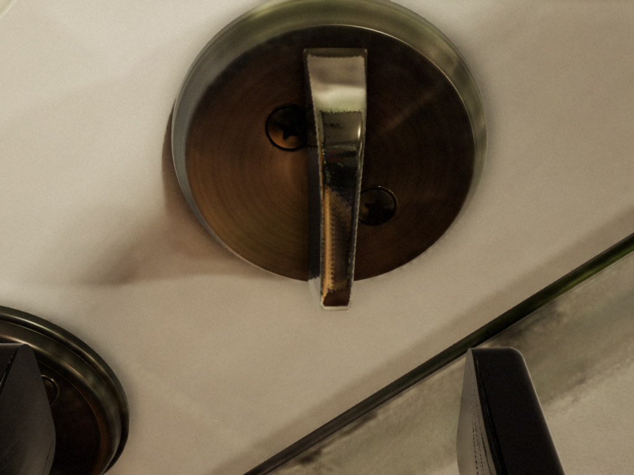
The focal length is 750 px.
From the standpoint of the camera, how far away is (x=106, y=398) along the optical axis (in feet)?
0.598

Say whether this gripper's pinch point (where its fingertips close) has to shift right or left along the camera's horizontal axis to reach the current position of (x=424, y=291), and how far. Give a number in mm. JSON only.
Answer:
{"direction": "right", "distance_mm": 34}

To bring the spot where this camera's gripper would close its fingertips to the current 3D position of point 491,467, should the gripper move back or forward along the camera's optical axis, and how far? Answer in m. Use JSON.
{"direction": "back", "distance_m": 0.026}

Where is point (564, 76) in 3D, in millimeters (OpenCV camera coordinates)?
(48, -31, 145)

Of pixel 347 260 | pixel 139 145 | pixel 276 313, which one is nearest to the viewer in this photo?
pixel 347 260

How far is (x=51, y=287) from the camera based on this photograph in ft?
0.566

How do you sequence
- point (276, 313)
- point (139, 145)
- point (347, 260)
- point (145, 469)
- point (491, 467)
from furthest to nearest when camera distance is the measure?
point (145, 469) > point (276, 313) > point (139, 145) > point (347, 260) > point (491, 467)

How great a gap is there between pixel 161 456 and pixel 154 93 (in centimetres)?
10.6

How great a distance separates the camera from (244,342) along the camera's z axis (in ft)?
0.597

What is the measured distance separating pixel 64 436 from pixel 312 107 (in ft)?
0.368

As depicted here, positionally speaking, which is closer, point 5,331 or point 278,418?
point 5,331

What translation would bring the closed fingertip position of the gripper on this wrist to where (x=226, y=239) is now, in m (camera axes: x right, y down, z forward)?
(-0.009, -0.019, 0.045)

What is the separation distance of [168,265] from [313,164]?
55 millimetres

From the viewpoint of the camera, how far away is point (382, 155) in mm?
143

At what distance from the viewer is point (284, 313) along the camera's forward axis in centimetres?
17.7

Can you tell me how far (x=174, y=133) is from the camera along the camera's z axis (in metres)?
0.145

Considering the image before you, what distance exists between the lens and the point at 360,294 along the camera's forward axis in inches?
6.84

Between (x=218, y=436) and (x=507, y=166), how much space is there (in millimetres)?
105

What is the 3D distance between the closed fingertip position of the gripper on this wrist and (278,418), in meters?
0.092

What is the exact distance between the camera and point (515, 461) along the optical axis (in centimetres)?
8.2

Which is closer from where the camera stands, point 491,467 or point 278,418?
point 491,467

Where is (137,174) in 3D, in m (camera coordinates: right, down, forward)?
(-0.038, -0.013, 0.156)

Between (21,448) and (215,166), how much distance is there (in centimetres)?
6.7

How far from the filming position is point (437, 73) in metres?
0.134

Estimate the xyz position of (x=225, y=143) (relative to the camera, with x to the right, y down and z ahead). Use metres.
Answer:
(-0.017, -0.018, 0.142)

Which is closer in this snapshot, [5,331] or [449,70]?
[449,70]
